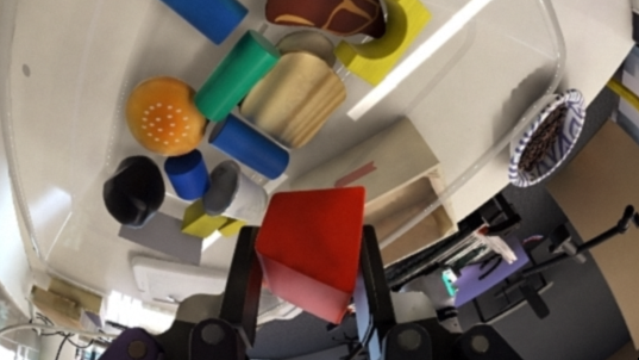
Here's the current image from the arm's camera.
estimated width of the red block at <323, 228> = 31 millimeters
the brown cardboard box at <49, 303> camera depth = 332 millimeters
